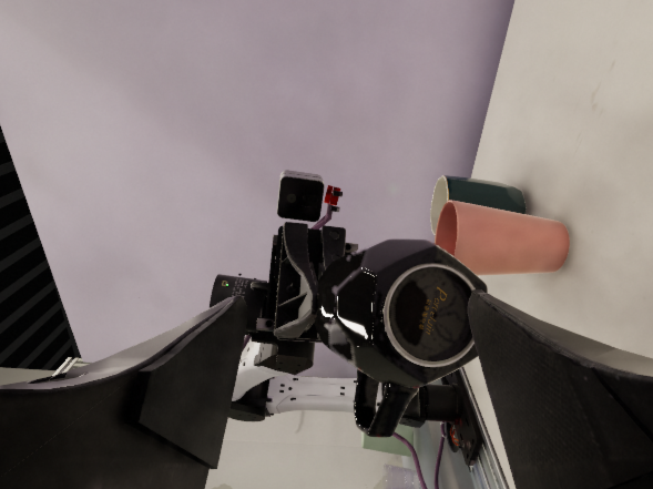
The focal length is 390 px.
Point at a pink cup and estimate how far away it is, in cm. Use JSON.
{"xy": [475, 247], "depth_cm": 40.8}
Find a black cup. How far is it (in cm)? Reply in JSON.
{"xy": [388, 305], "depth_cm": 16.9}
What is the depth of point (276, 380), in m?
0.669
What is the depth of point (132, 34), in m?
0.674
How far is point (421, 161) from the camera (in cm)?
78.5
